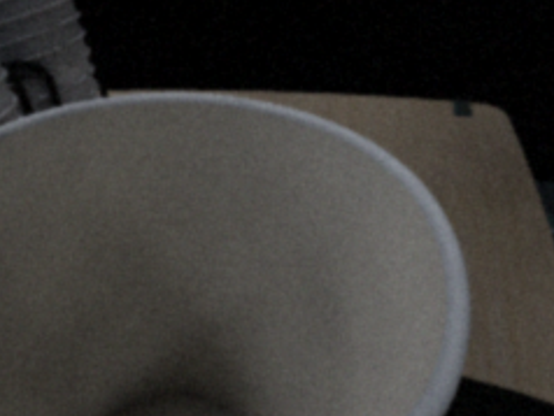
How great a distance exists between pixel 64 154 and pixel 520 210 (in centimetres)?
30.3

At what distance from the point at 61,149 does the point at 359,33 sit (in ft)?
5.032

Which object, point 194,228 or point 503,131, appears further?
point 503,131

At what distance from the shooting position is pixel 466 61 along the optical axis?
4.629 ft

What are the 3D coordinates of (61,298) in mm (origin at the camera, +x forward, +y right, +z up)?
(96, -51, -23)

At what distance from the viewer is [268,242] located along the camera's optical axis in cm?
10.2

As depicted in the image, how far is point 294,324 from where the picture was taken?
106mm

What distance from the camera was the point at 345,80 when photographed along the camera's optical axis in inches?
60.50

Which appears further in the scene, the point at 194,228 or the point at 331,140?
the point at 194,228

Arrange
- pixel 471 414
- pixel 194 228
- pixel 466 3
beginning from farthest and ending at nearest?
pixel 466 3, pixel 194 228, pixel 471 414

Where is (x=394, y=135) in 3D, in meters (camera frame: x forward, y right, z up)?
(0.385, 0.107, 0.062)

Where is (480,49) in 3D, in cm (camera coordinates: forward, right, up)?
(137.4, 74.0, 51.5)

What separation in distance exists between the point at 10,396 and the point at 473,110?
1.476ft

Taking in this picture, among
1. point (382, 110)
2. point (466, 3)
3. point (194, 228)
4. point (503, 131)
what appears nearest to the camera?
point (194, 228)

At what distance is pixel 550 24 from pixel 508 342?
149.6 centimetres

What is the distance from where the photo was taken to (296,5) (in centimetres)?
145.6

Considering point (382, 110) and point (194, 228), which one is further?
point (382, 110)

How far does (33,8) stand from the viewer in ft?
0.727

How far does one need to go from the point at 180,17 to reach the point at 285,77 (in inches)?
19.07

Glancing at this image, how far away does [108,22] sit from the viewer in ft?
5.329

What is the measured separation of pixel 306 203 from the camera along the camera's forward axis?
9.3 cm

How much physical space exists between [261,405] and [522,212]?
0.247 metres

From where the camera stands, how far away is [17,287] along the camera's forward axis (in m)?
0.083
